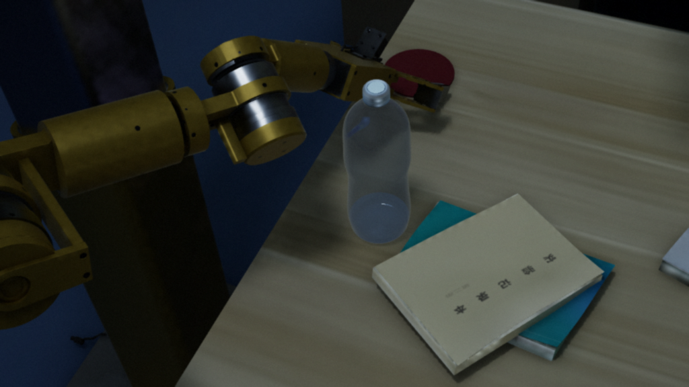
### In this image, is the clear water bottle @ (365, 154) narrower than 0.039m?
no

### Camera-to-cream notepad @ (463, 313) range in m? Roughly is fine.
0.89m

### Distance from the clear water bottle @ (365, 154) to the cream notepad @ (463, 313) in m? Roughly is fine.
0.18m

